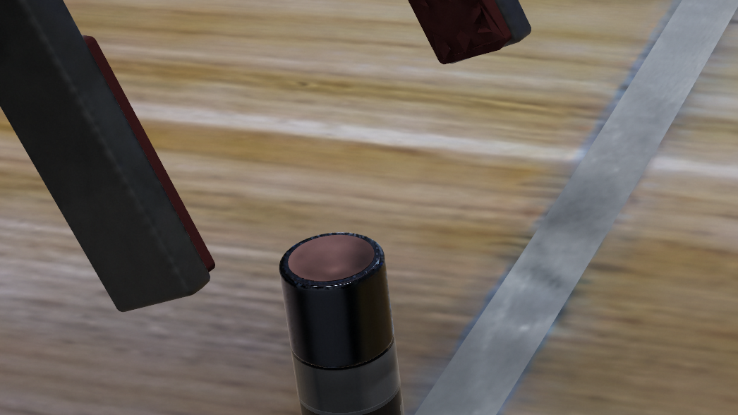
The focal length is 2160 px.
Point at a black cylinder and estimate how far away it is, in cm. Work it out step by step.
Location: (322, 330)
Edges: (288, 333), (392, 320)
Apparent span = sqrt((392 - 288)**2 + (333 - 320)**2) = 105 px
Real span ~ 1.9 cm
Depth = focal length * real span / apparent span = 2160 * 1.9 / 105 = 39.1 cm
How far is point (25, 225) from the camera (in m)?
0.559
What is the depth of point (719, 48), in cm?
60.7
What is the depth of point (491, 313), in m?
0.499
